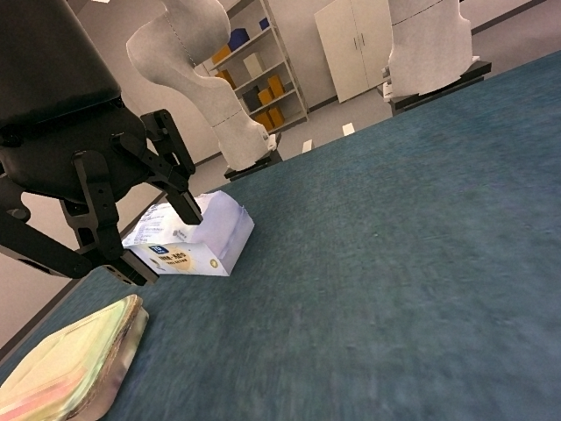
Seen from the camera, which is farther off, the spot at (x=195, y=238) or the spot at (x=2, y=104)? -> the spot at (x=195, y=238)
What's the depth of the spot at (x=115, y=396) in this frame in mm? -> 237 millimeters
Based on this photo, what's the distance between the spot at (x=24, y=30) and the spot at (x=2, y=104) in mm? -> 32 millimeters
How much farther off is the spot at (x=24, y=415) than the spot at (x=63, y=258) in mm? -> 104 millimeters
What distance is the spot at (x=22, y=36) from the camera at in mm? -> 85 millimeters
i need the depth for the spot at (x=24, y=30)
In mm, please. -> 85 millimeters
Estimate how far the spot at (x=195, y=238) lies from the spot at (x=24, y=415) in the physical scene. In mm, please. -> 246 millimeters
What distance separates the spot at (x=22, y=36) from the spot at (x=115, y=396) in mm? -> 335 millimeters
